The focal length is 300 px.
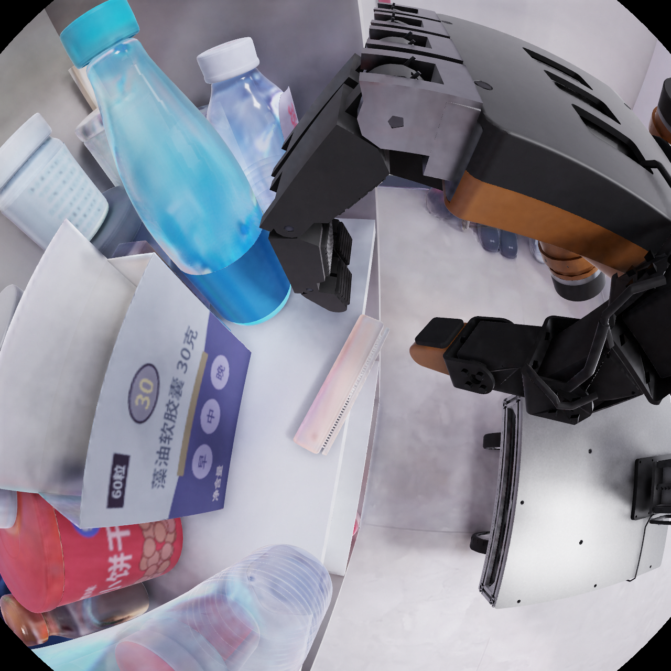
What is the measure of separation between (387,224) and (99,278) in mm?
1407

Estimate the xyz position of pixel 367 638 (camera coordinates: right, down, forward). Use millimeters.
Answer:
(114, 1074, 678)

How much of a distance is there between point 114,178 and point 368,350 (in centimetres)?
22.5

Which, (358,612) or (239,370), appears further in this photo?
(358,612)

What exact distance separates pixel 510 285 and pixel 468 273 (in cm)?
19.8

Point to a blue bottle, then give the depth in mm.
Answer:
(174, 172), 105 mm

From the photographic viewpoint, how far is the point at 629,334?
0.225 feet

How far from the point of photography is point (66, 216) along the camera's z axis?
4.35 inches

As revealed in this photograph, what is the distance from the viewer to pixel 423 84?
0.05 metres

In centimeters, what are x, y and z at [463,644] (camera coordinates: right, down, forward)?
(46.3, 112.1, 60.6)

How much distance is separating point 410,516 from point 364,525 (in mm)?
160

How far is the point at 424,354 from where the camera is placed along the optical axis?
0.512ft

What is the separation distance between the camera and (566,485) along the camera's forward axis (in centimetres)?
49.6

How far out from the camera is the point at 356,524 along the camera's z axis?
0.69 metres

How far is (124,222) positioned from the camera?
0.449 ft

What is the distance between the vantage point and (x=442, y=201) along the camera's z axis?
4.201 feet

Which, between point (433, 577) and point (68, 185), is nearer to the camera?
point (68, 185)

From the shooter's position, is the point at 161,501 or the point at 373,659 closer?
the point at 161,501

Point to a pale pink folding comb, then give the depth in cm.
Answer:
(356, 358), 19.9 cm
